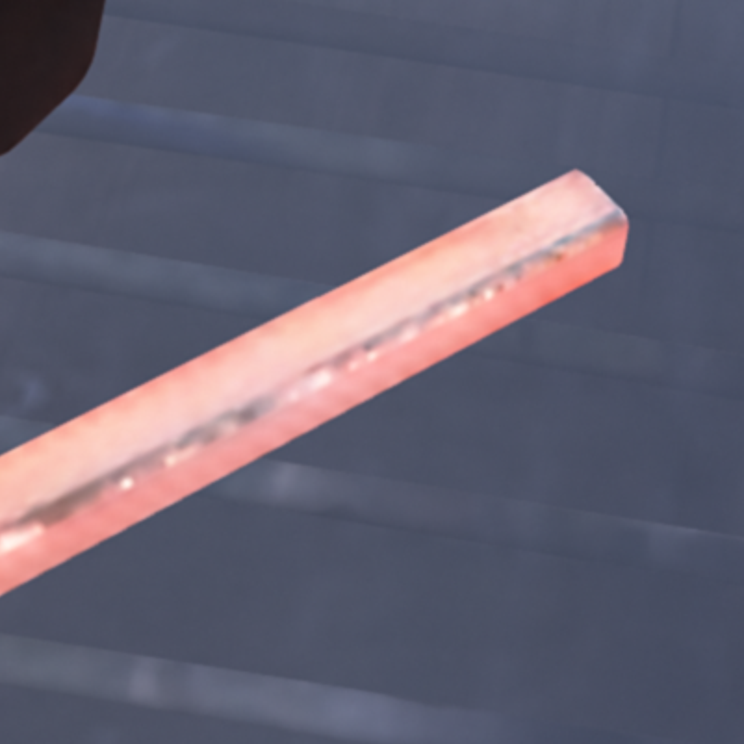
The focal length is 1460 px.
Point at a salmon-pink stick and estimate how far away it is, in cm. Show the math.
Position in the image: (169, 451)
Edge pixels: (180, 365), (233, 470)
Size in the image = √((233 − 180)² + (470 − 365)²) = 118 px
Physical size ≈ 1.0 cm
Distance from the camera = focal length × physical size ÷ size in the image = 1460 × 1.0 ÷ 118 = 12.4 cm
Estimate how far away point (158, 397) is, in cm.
12.4
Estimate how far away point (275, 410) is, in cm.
12.5
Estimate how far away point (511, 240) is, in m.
0.14
